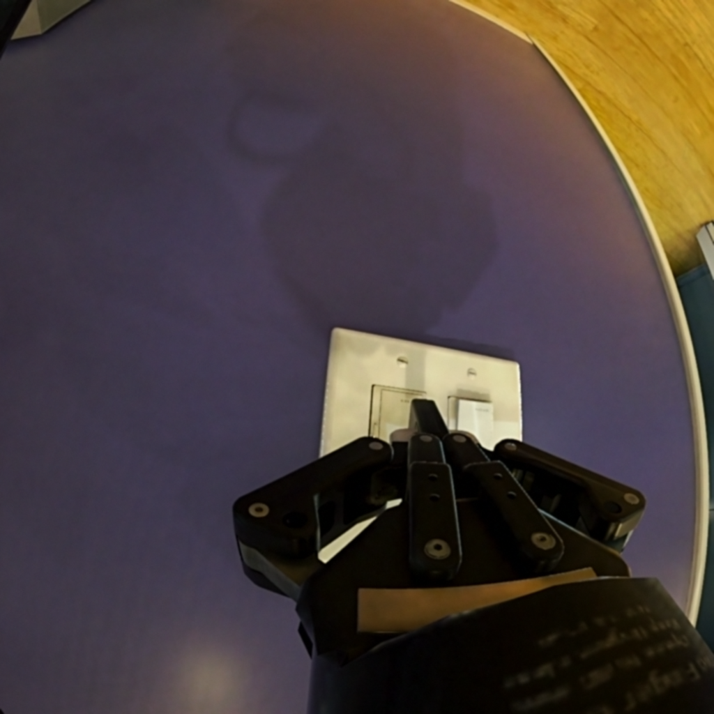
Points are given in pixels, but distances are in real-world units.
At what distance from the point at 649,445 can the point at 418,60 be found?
0.523m

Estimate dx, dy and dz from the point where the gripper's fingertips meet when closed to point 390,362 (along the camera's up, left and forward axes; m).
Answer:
(0.026, 0.012, 0.025)

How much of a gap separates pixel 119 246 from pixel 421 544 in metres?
0.208

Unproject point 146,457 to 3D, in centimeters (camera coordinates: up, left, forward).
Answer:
(-4.8, 10.0, 14.5)

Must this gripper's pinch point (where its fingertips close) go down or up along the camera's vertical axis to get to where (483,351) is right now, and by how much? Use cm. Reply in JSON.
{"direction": "up", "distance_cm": 3.2}

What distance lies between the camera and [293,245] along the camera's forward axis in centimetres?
20.3

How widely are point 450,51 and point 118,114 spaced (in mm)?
483

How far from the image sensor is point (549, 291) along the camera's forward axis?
26.8 cm

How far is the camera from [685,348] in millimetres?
345

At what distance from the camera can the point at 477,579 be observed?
64 millimetres

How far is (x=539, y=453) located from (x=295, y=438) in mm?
112

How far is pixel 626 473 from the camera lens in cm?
24.3

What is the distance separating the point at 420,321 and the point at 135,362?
163mm

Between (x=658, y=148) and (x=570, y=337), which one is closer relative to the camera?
(x=570, y=337)

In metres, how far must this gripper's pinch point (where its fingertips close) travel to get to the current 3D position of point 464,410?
0.038

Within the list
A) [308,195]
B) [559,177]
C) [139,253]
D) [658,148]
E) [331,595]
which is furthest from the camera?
[658,148]

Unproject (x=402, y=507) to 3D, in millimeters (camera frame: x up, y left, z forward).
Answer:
(-41, -12, 90)

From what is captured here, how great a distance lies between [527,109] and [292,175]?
42.8 cm

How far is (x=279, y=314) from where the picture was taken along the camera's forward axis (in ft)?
0.616

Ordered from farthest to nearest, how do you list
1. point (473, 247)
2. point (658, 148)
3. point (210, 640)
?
point (658, 148), point (473, 247), point (210, 640)

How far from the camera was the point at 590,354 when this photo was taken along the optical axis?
0.868ft

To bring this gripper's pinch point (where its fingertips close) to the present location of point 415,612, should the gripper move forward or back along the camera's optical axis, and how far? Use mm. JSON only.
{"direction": "back", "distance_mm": 114}

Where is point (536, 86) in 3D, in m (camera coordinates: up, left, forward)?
(0.506, -0.336, 0.475)

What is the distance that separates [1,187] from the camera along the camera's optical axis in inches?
5.75

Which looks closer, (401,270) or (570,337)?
(401,270)

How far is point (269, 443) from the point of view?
0.166 metres
